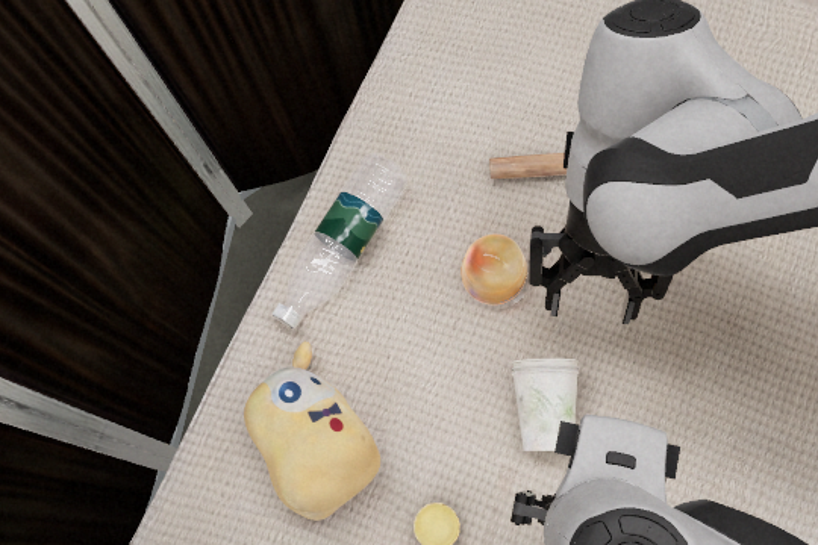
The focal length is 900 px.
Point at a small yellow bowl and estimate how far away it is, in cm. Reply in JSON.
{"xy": [429, 532], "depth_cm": 95.8}
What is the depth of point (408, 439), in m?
0.996
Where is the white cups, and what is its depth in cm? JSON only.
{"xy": [537, 398], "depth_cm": 93.0}
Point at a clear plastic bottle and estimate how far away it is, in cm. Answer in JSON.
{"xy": [358, 212], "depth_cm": 102.1}
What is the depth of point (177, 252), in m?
1.565
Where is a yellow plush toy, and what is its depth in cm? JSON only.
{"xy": [308, 476], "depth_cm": 90.4}
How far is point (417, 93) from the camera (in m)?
1.129
